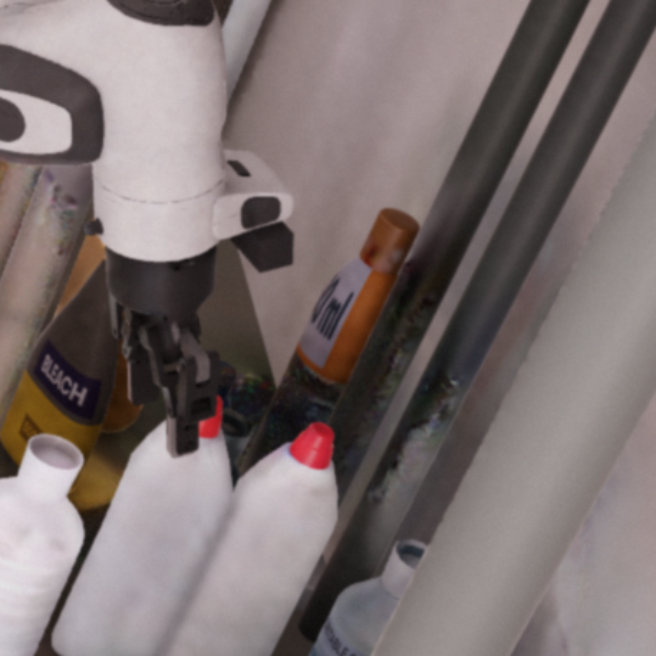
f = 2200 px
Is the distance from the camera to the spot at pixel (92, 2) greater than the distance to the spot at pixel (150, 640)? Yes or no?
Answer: No.
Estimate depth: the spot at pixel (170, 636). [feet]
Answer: 6.0 ft.
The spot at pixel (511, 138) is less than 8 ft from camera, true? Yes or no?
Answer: Yes.
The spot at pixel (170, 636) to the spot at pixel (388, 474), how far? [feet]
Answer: 0.8 ft.
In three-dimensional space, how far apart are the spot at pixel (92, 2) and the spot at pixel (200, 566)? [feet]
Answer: 1.9 ft.
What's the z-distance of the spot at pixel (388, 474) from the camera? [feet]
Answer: 6.1 ft.
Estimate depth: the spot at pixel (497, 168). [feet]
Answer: 6.0 ft.
